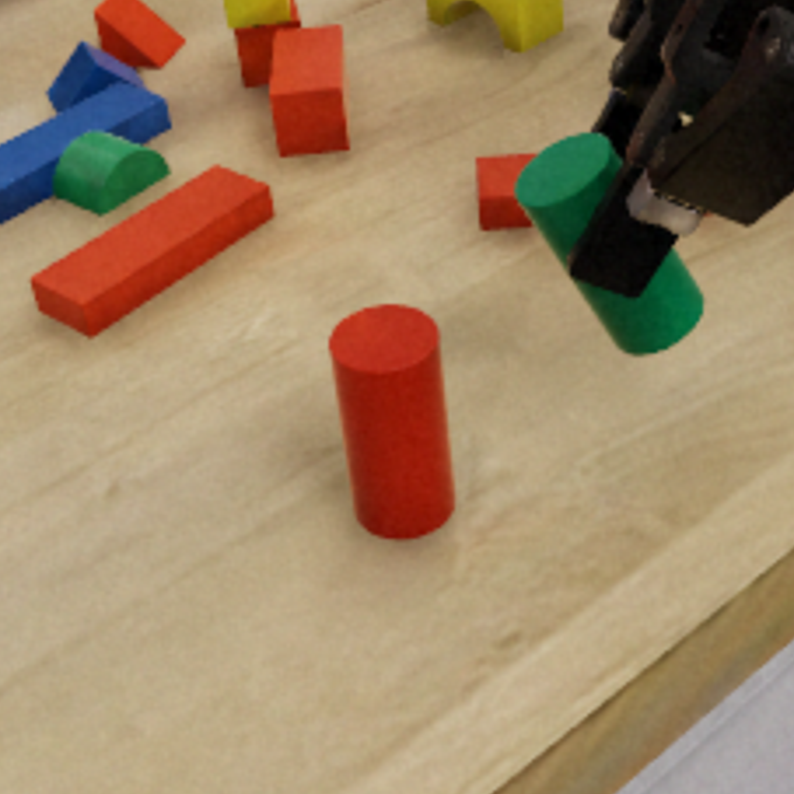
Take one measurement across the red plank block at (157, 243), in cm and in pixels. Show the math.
Real span ≈ 9.2 cm
Edge pixels: (49, 316), (254, 179)
Span in the image = √((254 − 49)² + (316 − 179)²) = 247 px
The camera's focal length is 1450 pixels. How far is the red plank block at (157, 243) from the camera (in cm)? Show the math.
Distance from the camera = focal length × real span ÷ span in the image = 1450 × 9.2 ÷ 247 = 54.0 cm
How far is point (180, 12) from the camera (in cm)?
72.5
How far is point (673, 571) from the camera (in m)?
0.382
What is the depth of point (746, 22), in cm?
33.8
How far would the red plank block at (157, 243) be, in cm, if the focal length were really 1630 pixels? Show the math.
Distance from the camera = focal length × real span ÷ span in the image = 1630 × 9.2 ÷ 247 = 60.7 cm
